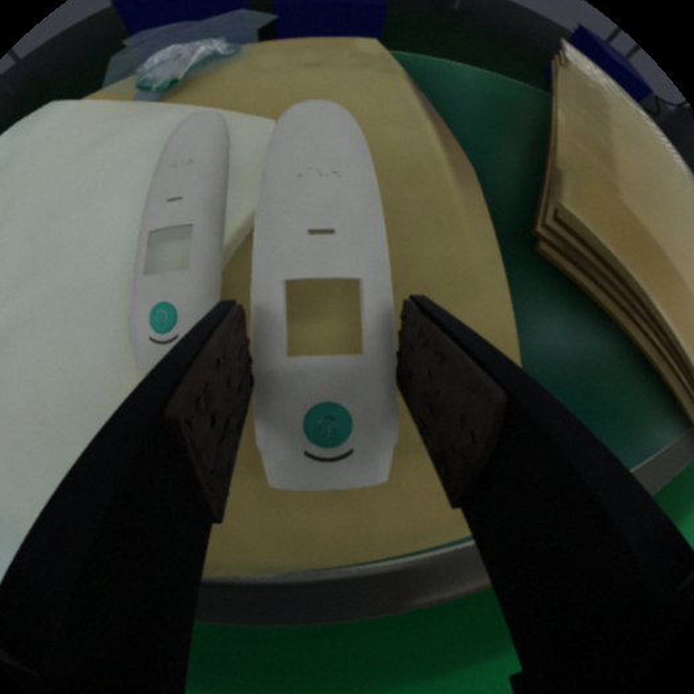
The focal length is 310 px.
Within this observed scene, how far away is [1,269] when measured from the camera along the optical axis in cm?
9.5

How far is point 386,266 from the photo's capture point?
0.273 ft

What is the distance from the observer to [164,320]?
9.6 centimetres

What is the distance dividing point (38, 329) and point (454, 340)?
177mm

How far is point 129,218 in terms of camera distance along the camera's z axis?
0.356 feet

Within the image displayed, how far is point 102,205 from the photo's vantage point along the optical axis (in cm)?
10.7

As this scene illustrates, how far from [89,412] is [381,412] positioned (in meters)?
0.122

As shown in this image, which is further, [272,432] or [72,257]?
[72,257]

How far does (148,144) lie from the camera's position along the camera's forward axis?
11.3 centimetres

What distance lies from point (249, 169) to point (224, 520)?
151 millimetres

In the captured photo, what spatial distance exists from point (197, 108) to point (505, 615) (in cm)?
21.8

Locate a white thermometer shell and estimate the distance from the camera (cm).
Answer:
(339, 427), 7.3 cm

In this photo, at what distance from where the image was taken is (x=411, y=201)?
0.126 metres

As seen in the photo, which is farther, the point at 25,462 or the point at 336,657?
the point at 336,657

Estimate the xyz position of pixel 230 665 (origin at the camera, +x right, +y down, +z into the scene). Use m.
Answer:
(-0.073, 0.211, 0.113)

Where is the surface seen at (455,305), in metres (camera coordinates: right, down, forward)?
(0.046, -0.018, 0.123)

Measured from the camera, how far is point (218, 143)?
0.362 feet

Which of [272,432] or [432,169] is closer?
[272,432]
